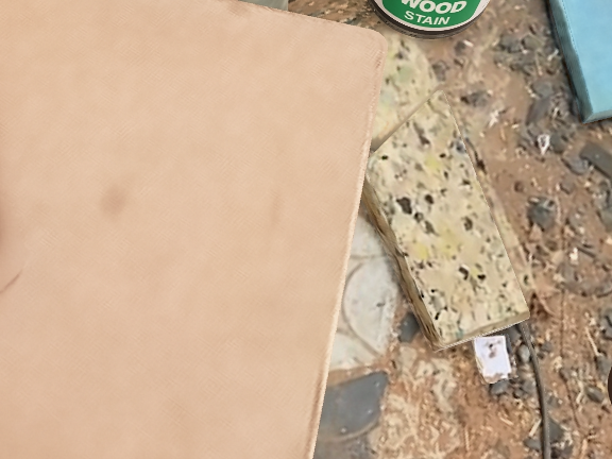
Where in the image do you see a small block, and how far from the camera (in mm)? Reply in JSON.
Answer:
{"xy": [493, 368], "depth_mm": 814}

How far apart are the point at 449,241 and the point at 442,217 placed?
29 millimetres

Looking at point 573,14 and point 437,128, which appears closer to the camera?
point 437,128

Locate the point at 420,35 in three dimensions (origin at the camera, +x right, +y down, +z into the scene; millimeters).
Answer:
(153, -261, 942)

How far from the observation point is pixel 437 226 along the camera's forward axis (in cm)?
79.0

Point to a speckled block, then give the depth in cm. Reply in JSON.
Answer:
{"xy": [447, 299], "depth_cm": 76.9}

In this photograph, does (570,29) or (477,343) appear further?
(570,29)

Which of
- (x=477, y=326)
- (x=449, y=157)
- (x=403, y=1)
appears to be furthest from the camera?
(x=403, y=1)

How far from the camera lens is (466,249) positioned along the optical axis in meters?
0.784

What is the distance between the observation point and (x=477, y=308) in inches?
30.20

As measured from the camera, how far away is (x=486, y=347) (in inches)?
32.23

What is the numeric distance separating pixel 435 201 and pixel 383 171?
68 mm

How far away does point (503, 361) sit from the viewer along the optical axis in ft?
2.676

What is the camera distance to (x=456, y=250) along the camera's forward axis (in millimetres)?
783

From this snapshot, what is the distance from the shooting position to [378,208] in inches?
31.98

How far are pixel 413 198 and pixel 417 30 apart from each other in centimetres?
26.6

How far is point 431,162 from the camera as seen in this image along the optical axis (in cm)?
81.0

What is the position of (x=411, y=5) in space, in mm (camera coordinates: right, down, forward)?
(133, -282, 885)

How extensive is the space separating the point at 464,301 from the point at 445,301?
0.021 meters
